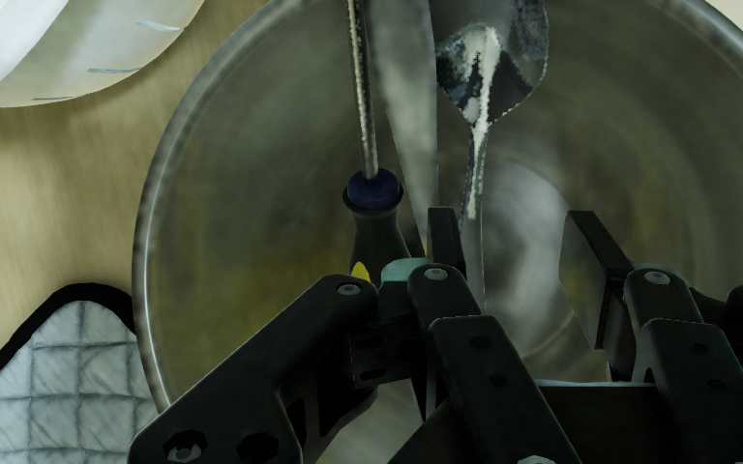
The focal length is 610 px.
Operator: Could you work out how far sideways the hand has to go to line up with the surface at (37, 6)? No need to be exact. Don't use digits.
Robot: Left thirteen centimetres.
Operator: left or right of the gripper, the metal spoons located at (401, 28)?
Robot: Left.
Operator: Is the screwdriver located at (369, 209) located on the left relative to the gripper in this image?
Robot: Yes.
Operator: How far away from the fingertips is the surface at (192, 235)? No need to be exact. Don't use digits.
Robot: Twelve centimetres.
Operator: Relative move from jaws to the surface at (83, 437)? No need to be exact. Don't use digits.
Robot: Left twenty centimetres, down eighteen centimetres, forward ten centimetres.
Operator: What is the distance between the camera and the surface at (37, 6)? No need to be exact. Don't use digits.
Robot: Sixteen centimetres.
